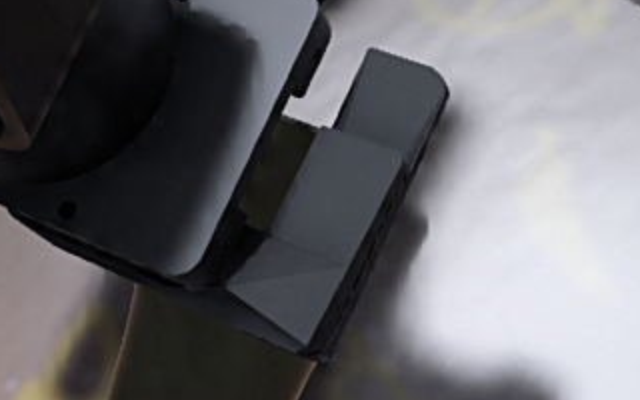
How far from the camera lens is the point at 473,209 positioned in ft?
1.597

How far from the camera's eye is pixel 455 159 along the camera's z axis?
1.620 feet

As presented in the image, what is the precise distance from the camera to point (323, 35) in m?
0.300

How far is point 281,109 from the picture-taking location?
29.3cm

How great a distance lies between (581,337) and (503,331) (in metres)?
0.024

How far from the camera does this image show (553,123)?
489mm

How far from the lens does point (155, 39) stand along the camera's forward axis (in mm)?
286

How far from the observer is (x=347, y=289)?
0.300 metres

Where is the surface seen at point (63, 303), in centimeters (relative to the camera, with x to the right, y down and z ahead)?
(-9.0, 3.6, 51.1)

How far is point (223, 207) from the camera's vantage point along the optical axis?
285 mm

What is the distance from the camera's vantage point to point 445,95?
0.313 metres

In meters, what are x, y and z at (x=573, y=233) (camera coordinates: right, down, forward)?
(0.080, 0.010, 0.477)

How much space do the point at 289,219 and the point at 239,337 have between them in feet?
0.436

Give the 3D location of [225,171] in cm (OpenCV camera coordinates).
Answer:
(-1.9, -0.6, 28.7)
